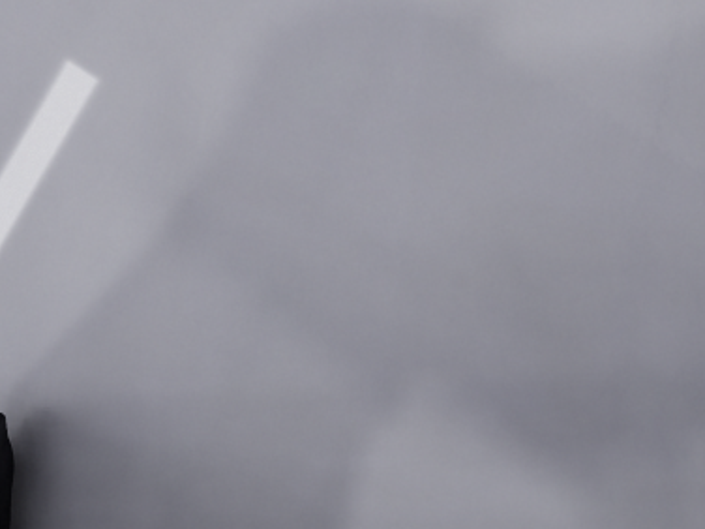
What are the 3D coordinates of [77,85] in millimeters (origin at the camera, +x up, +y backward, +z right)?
(22, -121, -33)

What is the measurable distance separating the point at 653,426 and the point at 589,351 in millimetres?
11

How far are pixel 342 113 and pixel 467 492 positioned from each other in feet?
0.149

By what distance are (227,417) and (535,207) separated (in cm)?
4.4

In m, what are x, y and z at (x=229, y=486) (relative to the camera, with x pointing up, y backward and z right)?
(-0.026, -0.115, -0.014)

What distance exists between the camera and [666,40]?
101mm

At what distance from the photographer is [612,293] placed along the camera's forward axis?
103 millimetres

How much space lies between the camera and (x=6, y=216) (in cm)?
12.3

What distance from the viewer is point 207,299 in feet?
0.381

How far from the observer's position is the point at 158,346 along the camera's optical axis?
0.387 feet

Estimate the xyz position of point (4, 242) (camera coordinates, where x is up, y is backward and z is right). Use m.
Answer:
(0.003, -0.123, -0.042)

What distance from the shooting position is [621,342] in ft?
0.337

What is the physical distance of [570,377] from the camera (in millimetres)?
104

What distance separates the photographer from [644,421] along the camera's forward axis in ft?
0.335

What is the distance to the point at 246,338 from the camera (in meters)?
0.115

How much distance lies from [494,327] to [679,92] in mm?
33

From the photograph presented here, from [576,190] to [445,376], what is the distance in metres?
0.026
